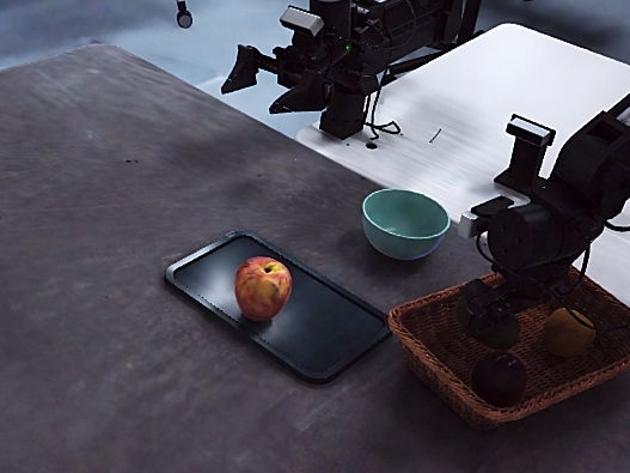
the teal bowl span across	12 centimeters.
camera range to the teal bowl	131 centimeters.
